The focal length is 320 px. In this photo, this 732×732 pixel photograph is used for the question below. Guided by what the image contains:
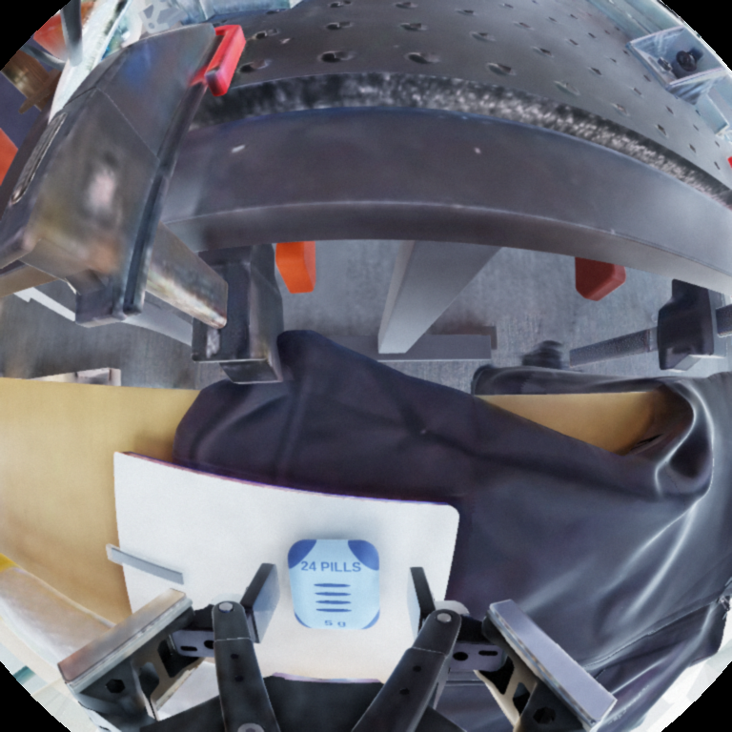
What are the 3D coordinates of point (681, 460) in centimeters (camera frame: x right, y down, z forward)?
(20.9, 6.3, 13.4)

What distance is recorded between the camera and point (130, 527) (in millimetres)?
143

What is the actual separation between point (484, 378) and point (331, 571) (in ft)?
2.172

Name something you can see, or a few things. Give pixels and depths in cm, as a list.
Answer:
- light blue box [335,594]: 12.0 cm

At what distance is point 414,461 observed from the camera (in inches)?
6.02

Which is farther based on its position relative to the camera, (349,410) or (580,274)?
(580,274)

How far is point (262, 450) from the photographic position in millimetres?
154

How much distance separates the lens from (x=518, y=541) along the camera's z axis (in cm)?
13.7

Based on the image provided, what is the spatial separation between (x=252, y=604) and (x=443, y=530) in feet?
0.315

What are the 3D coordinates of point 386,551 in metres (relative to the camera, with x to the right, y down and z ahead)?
(0.010, 0.092, 0.143)

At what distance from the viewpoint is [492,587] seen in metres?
0.138

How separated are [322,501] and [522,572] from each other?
114mm

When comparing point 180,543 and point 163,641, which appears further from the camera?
point 180,543

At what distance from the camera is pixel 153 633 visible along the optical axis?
59 millimetres

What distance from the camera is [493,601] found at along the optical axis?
0.136 metres

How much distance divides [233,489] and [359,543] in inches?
2.71

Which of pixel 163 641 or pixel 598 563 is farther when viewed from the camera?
pixel 598 563

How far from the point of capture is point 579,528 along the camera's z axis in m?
0.132
